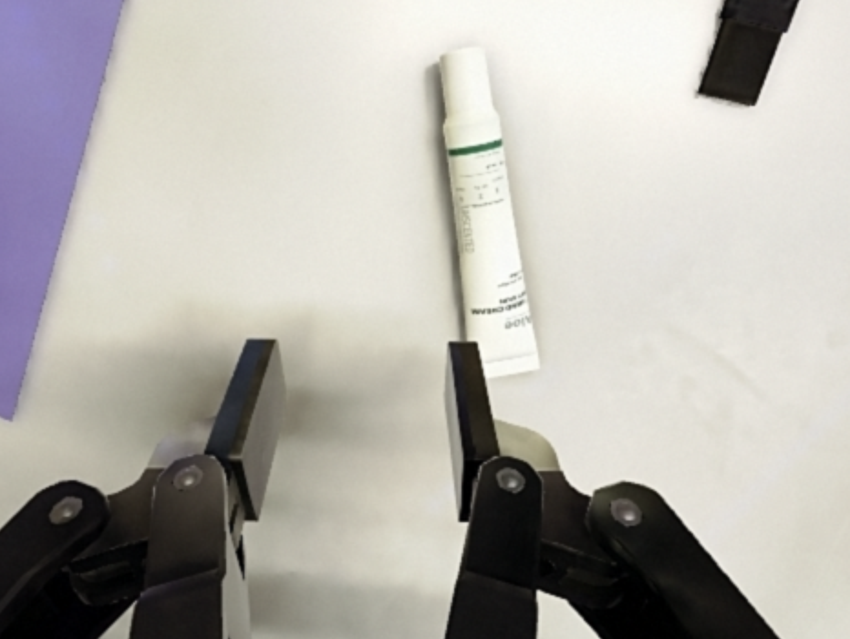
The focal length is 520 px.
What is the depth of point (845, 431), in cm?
26.4
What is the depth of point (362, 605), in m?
0.30
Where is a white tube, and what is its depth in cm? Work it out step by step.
Pixel: (491, 241)
Opposite edges: (459, 264), (519, 254)
Size in the image = √((519 - 459)² + (264 - 254)²) = 61 px
Real size ≈ 2.6 cm
Distance from the camera = focal length · real size / size in the image = 520 · 2.6 / 61 = 22.2 cm
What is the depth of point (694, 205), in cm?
23.0
